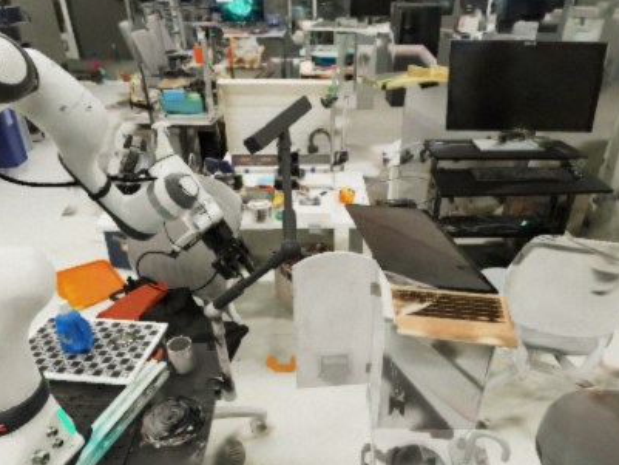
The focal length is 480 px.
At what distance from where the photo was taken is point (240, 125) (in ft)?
9.285

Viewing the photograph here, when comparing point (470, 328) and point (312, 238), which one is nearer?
point (470, 328)

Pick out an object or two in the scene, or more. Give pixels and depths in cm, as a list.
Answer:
- office chair (571, 292): 150.0 cm
- metal container (178, 359): 108.3 cm
- screen (522, 101): 243.2 cm
- laptop (403, 244): 124.1 cm

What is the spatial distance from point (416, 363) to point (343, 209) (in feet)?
3.504

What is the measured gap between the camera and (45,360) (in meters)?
1.073

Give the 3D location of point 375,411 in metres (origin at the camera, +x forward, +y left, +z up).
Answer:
(1.476, -0.215, -0.569)

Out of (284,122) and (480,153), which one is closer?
(284,122)

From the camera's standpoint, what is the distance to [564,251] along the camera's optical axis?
1.386 meters

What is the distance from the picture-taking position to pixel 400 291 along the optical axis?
1.244m

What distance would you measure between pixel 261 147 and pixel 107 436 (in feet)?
2.014

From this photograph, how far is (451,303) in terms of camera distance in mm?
1194

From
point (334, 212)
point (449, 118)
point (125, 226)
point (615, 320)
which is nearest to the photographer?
point (125, 226)

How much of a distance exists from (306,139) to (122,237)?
1223mm

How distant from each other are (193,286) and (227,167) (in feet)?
2.864

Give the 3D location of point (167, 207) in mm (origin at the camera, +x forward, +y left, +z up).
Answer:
(1047, 296, 50)

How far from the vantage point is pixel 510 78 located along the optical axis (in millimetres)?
2380

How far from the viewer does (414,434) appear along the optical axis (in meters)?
1.293

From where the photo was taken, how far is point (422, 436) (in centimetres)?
128.8
